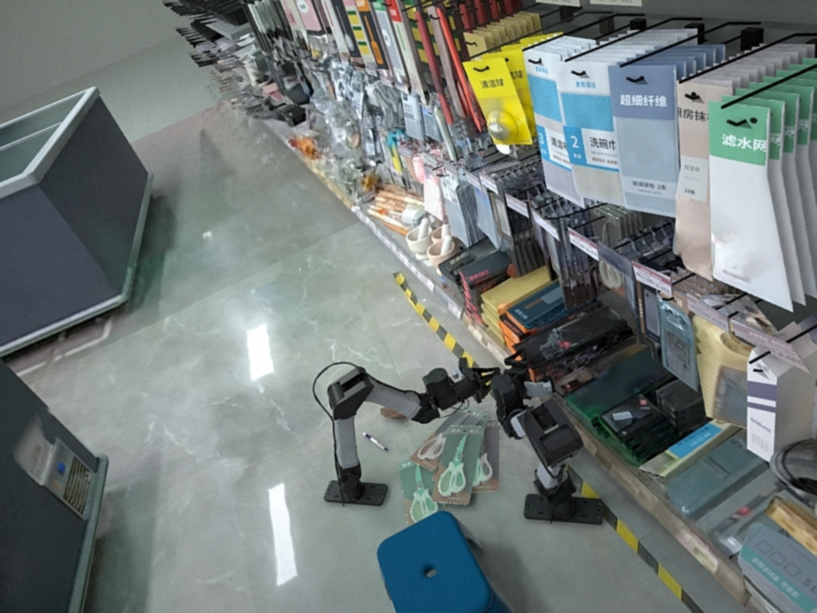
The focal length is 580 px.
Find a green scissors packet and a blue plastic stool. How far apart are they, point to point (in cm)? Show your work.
Green scissors packet: pixel (462, 446), depth ~ 175.5 cm
Blue plastic stool: pixel (454, 559), depth ~ 131.2 cm
Offset in the image plane ~ 15.9 cm
Depth offset = 175.5 - 131.2 = 44.3 cm
Total distance = sqrt(offset in the image plane**2 + depth offset**2) = sqrt(15.9**2 + 44.3**2) = 47.1 cm
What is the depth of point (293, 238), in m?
3.32
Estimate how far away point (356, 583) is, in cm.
156.2
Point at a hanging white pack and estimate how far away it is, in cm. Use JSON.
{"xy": [733, 176], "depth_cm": 86.5}
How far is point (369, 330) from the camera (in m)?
2.42
